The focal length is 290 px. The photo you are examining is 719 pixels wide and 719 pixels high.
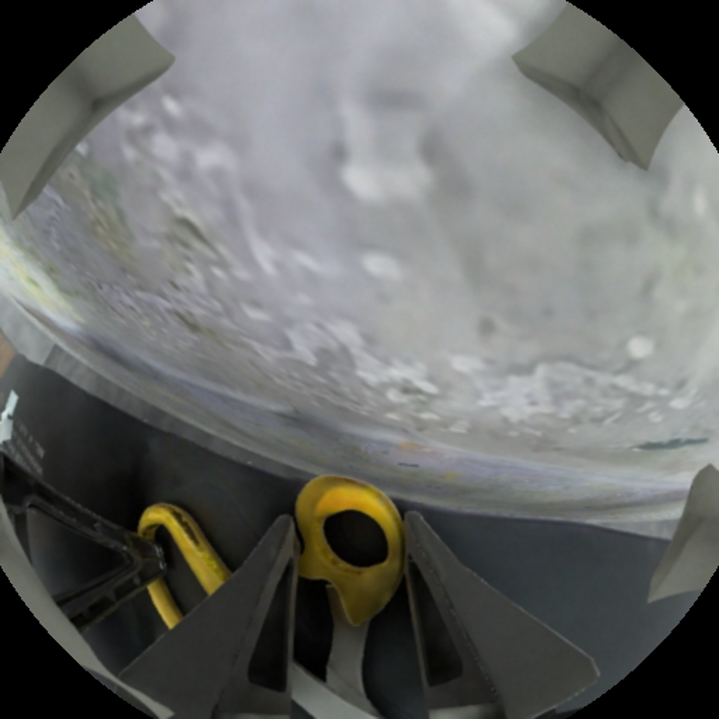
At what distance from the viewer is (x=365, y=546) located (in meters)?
0.090

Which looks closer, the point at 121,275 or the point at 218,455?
the point at 121,275

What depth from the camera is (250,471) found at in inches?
4.11

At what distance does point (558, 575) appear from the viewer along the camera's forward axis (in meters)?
0.075

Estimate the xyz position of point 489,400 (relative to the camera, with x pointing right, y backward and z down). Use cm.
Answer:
(3.8, -7.7, 1.2)

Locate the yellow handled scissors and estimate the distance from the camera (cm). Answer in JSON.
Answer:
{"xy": [344, 681], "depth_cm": 5.6}

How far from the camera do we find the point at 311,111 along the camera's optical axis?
0.082 ft

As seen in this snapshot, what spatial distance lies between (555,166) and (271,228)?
0.144 ft

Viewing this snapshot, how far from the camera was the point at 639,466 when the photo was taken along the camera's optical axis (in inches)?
3.66

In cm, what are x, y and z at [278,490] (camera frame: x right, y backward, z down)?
(-3.2, -10.1, 5.1)

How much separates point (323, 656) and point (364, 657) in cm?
1.6

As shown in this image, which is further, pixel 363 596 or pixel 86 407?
pixel 86 407

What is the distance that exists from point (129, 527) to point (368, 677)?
124 millimetres

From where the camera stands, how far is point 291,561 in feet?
0.242

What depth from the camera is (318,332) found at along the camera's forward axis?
71mm

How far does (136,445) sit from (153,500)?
0.030m

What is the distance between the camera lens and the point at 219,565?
0.257ft

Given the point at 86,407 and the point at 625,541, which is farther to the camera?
the point at 86,407
